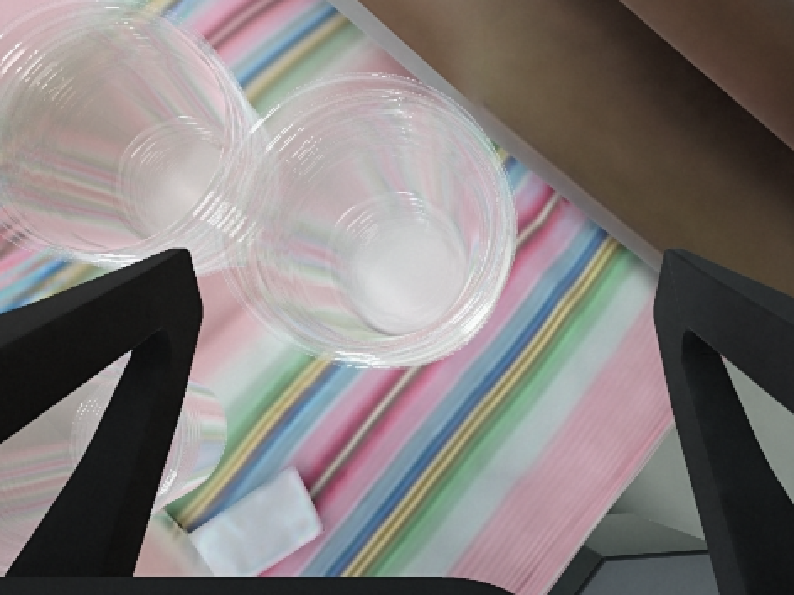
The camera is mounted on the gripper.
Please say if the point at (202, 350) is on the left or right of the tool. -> left
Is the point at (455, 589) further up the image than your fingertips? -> No.
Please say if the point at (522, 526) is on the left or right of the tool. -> right
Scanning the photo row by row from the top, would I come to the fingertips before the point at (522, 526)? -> Yes.
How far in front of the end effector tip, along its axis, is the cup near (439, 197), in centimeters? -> Approximately 9.7 cm.
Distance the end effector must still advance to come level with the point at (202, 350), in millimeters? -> 126 mm forward.
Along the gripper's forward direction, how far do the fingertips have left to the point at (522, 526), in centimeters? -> I'd say 7.6 cm.
